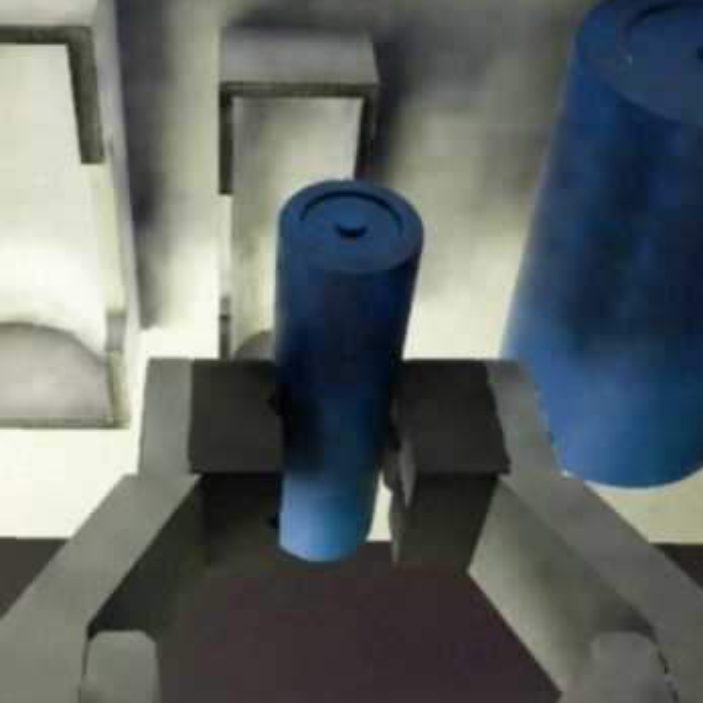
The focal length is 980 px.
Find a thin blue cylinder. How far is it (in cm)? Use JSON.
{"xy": [339, 227], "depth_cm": 9.5}
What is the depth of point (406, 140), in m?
0.134
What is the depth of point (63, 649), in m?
0.081
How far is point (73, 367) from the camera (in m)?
0.152
